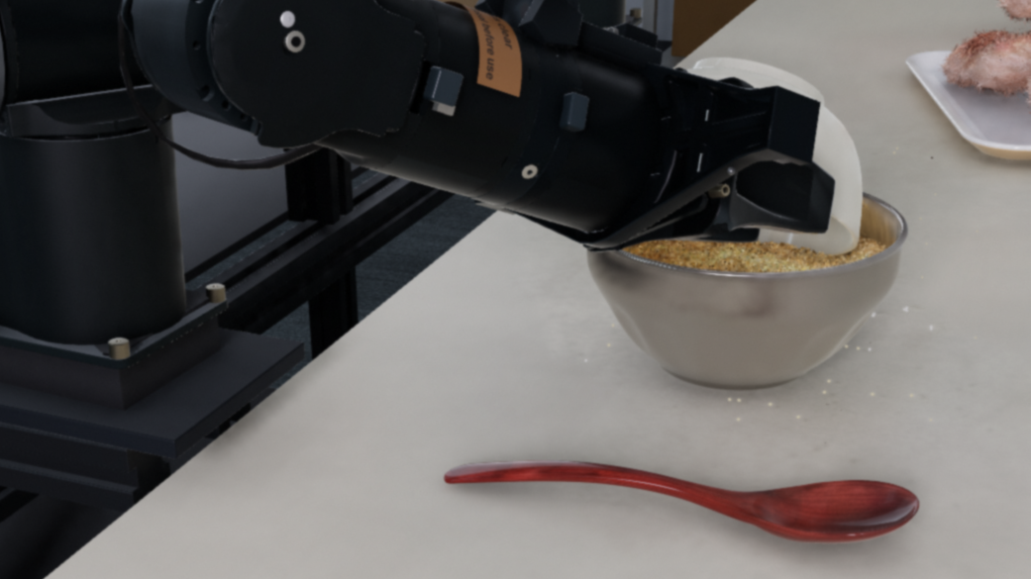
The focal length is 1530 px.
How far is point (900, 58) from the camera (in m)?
1.200
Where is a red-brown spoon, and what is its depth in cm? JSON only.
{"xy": [887, 514], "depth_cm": 55.0}
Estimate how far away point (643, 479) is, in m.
0.575
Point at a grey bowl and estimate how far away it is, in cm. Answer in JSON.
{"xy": [814, 321], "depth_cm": 62.5}
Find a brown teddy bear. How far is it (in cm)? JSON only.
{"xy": [973, 65], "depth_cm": 105.9}
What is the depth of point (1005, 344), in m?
0.709
